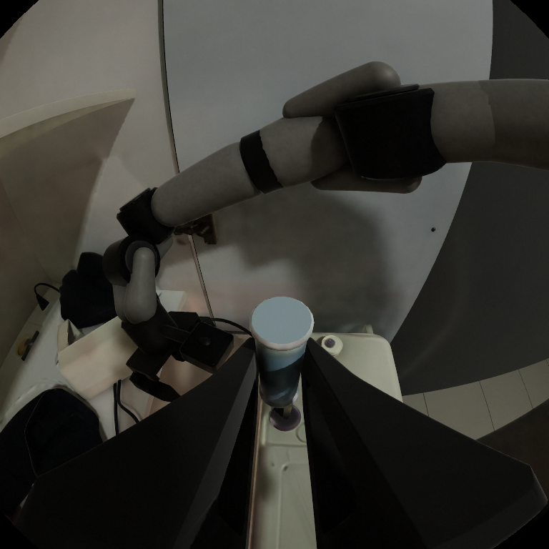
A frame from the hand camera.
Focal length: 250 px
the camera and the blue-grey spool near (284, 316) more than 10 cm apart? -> no
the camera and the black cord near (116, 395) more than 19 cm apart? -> yes
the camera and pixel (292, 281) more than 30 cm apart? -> yes
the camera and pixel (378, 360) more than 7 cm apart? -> yes
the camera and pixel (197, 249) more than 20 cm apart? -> yes
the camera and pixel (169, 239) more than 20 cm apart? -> yes
